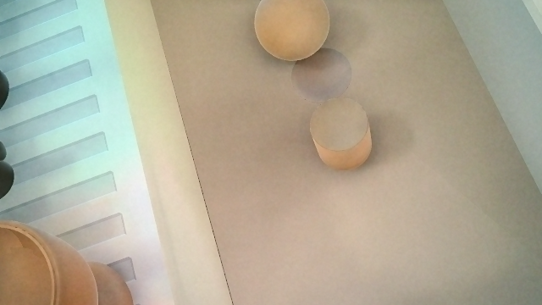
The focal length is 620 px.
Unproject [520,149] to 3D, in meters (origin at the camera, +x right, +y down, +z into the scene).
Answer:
(0.124, -0.001, 0.307)

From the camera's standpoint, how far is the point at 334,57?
1.140 ft

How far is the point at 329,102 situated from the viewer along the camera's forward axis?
30.6 centimetres

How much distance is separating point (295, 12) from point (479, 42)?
94 mm

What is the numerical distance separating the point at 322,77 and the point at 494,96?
3.58 inches

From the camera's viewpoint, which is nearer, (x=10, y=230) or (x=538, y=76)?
(x=10, y=230)

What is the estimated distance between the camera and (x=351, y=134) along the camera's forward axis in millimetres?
298

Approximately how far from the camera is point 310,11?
0.319m

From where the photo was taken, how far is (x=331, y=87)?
342 mm

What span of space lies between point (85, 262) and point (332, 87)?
187 millimetres

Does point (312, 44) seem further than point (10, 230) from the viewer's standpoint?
Yes

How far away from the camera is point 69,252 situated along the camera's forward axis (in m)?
0.187

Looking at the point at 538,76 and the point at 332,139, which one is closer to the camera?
the point at 538,76

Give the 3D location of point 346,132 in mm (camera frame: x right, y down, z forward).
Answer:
(37, -10, 299)

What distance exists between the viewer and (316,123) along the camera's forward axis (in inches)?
11.96

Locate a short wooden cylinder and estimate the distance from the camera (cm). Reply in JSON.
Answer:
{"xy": [340, 132], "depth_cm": 29.9}

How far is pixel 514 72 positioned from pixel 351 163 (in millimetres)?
88

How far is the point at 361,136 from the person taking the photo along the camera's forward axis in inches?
11.68
